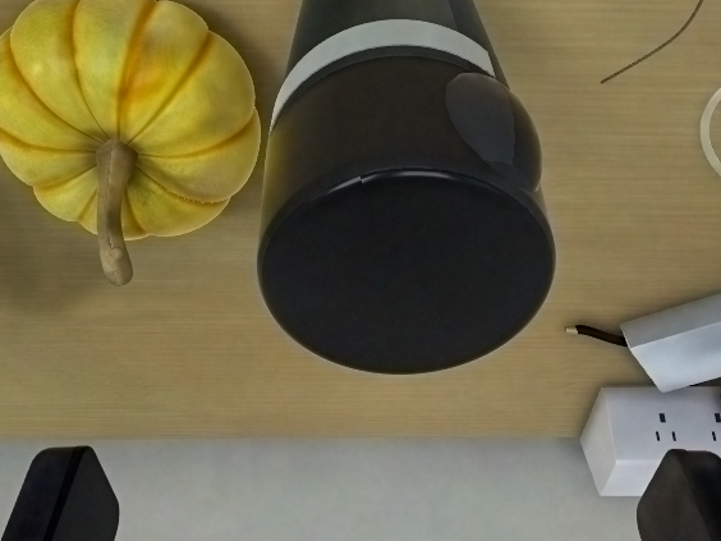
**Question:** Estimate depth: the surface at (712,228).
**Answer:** 43.1cm.

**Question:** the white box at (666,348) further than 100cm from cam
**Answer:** No.

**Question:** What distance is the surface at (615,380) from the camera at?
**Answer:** 54.3cm.

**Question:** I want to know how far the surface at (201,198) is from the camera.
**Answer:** 33.3cm.

